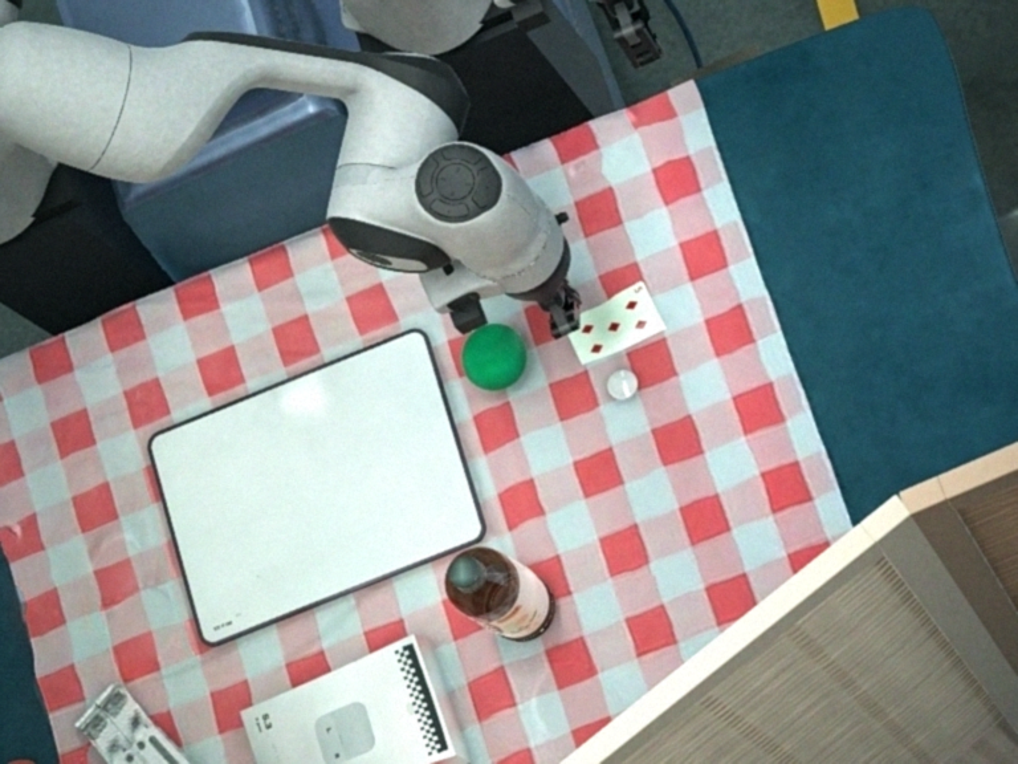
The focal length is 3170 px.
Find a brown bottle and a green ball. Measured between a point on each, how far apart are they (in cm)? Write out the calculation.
Brown bottle: at (504, 596), depth ≈ 280.8 cm
Green ball: at (493, 358), depth ≈ 296.9 cm
Difference in the image plane ≈ 21.2 cm
Depth difference = 296.9 - 280.8 = 16.1 cm
Distance = √(difference in the image plane² + depth difference²) = √(21.2² + 16.1²) = 26.6 cm
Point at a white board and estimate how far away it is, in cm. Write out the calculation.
Location: (333, 524)
Edge pixels: (172, 543), (457, 431)
Size in pixels = √((457 - 172)² + (543 - 431)²) = 306 px
Physical size ≈ 30.3 cm
Depth = focal length × physical size / size in pixels = 3170 × 30.3 / 306 = 313.9 cm
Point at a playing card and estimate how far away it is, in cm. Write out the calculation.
Location: (622, 311)
Edge pixels: (572, 343), (653, 304)
Size in pixels = √((653 - 572)² + (343 - 304)²) = 90 px
Physical size ≈ 8.6 cm
Depth = focal length × physical size / size in pixels = 3170 × 8.6 / 90 = 302.9 cm
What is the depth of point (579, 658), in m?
2.929
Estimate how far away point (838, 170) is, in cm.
297.7
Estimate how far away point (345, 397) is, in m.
3.064
